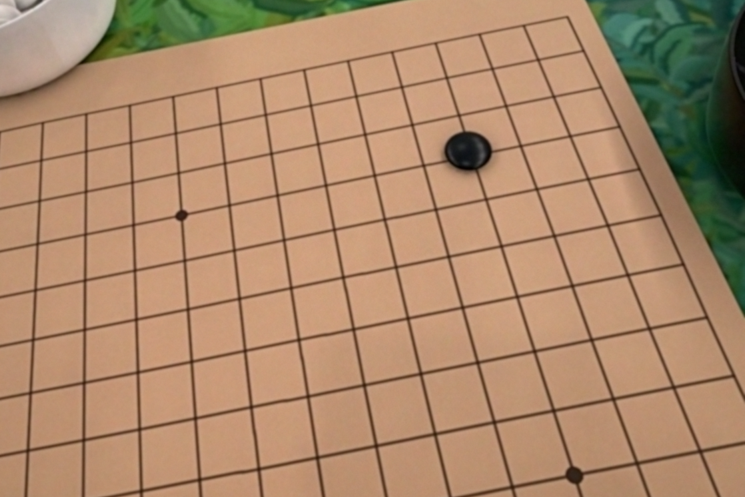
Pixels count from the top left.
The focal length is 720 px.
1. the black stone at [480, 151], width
0.022 metres wide.
